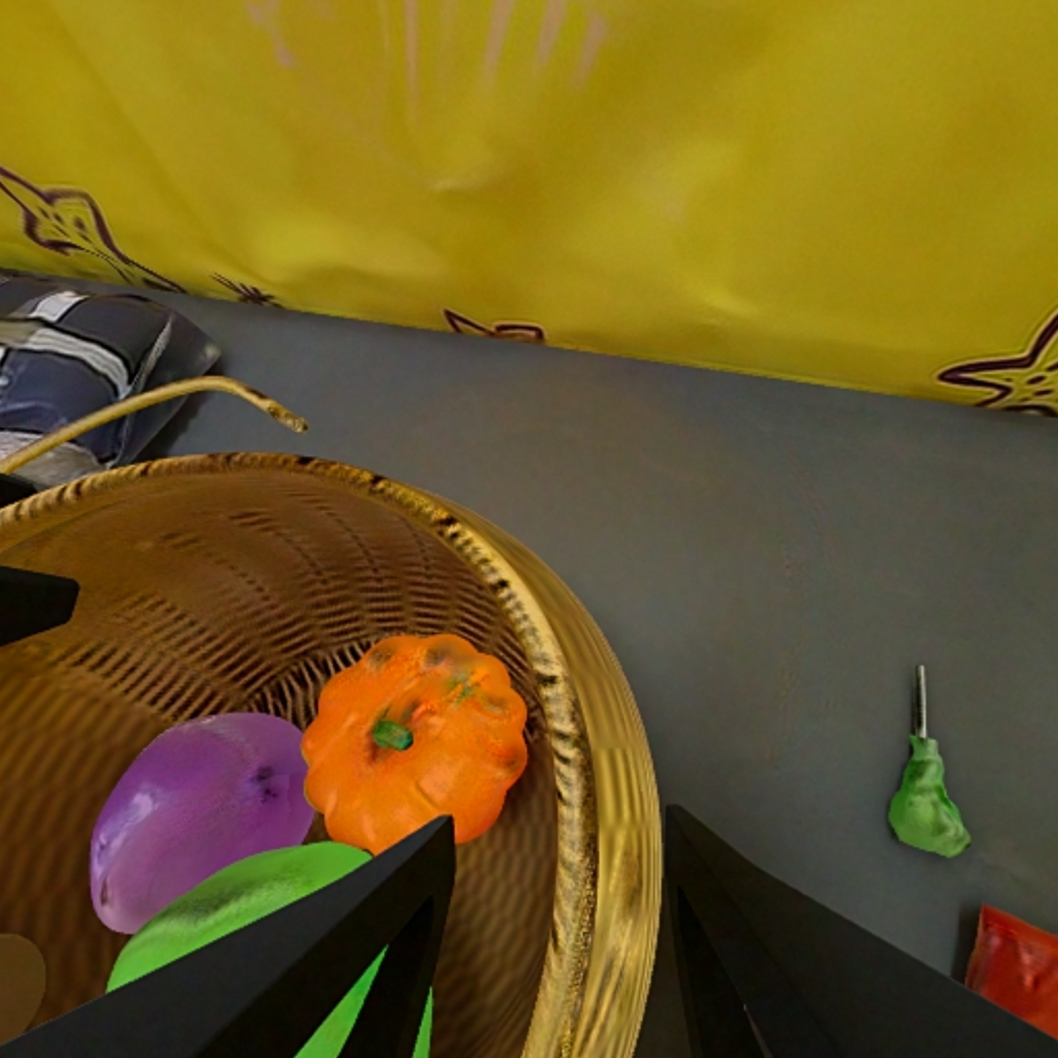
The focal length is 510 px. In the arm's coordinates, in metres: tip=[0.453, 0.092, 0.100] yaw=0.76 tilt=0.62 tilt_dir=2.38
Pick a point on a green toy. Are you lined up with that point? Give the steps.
Green toy: pixel (926, 802)
Spot straight below the gripper: (585, 823)
Error right in the picture ~ 0.135 m
Error up in the picture ~ 0.007 m
Picture right, in the arm's axes = (cos(yaw), sin(yaw)) = (cos(0.76), sin(0.76)) = (0.725, 0.689)
Picture up, in the arm's axes = (-sin(yaw), cos(yaw)) = (-0.689, 0.725)
Move = error right * picture right + error up * picture up = 0.135 * (0.725, 0.689) + 0.007 * (-0.689, 0.725) = (0.093, 0.098) m
Goal = tip + move = (0.453, 0.092) + (0.093, 0.098) = (0.546, 0.190) m
Distance to move = sqrt(0.093**2 + 0.098**2) = 0.135 m
Lined up (within 0.02 m)? 0.135 >= 0.02, so no
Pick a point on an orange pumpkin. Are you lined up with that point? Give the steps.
Orange pumpkin: pixel (451, 736)
Spot straight below the gripper: (585, 823)
Error right in the picture ~ -0.044 m
Error up in the picture ~ 0.028 m
Picture right, in the arm's axes = (cos(yaw), sin(yaw)) = (cos(0.76), sin(0.76)) = (0.725, 0.689)
Picture up, in the arm's axes = (-sin(yaw), cos(yaw)) = (-0.689, 0.725)
Move = error right * picture right + error up * picture up = -0.044 * (0.725, 0.689) + 0.028 * (-0.689, 0.725) = (-0.051, -0.010) m
Goal = tip + move = (0.453, 0.092) + (-0.051, -0.010) = (0.402, 0.082) m
Distance to move = sqrt((-0.051)**2 + (-0.010)**2) = 0.052 m
Lined up (within 0.02 m)? 0.052 >= 0.02, so no
